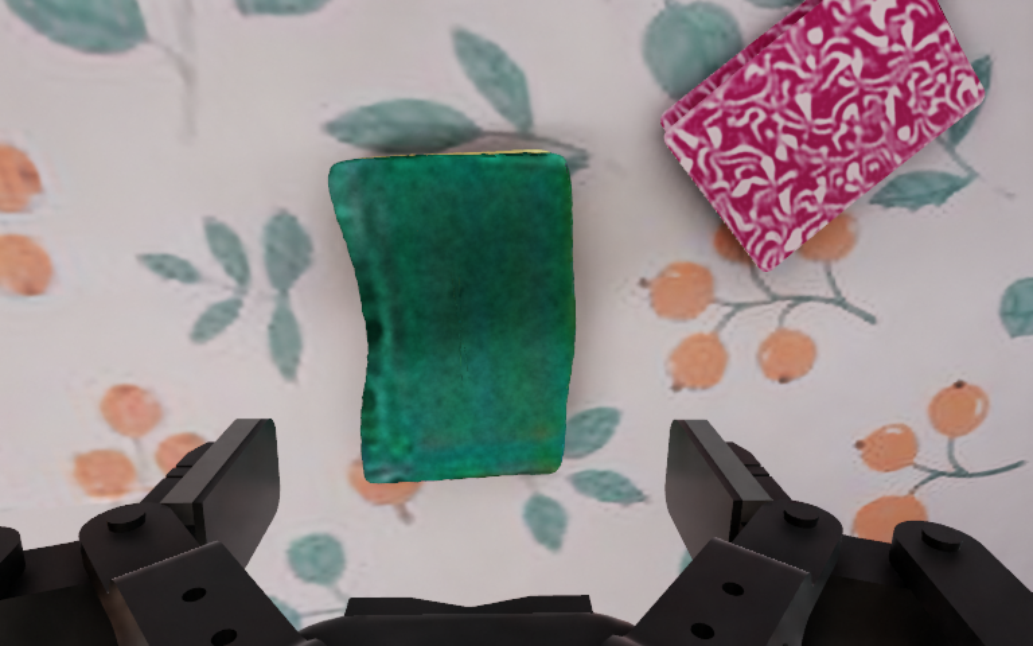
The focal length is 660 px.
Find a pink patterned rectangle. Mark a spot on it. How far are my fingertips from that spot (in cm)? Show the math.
Where the fingertips would meet: pixel (475, 447), depth ≈ 15.1 cm
Pink patterned rectangle: pixel (866, 73), depth ≈ 20.4 cm
Ahead = object depth - fingertip depth = 20.4 - 15.1 = 5.3 cm
Right of the fingertips ≈ 11.7 cm
Down from the fingertips ≈ -10.5 cm
Distance = √(ahead² + right² + down²) = √(5.3² + 11.7² + (-10.5)²) = 16.6 cm
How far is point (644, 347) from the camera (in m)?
0.231
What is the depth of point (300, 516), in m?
0.241
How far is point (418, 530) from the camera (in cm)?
24.5
